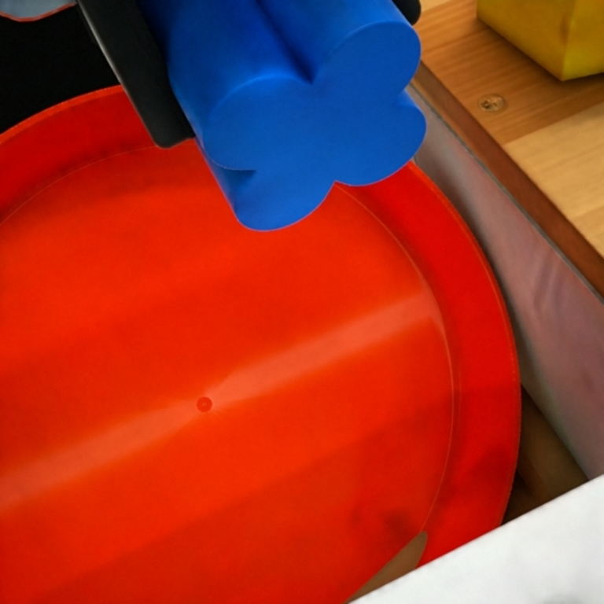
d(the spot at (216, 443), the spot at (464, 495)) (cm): 7.7
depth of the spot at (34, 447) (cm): 23.4
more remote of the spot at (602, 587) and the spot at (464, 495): spot at (464, 495)
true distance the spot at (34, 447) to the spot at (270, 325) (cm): 7.6
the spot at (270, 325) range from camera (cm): 25.0
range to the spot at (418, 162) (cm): 27.0
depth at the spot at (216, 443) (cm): 24.4
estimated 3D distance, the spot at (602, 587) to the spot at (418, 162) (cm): 15.7
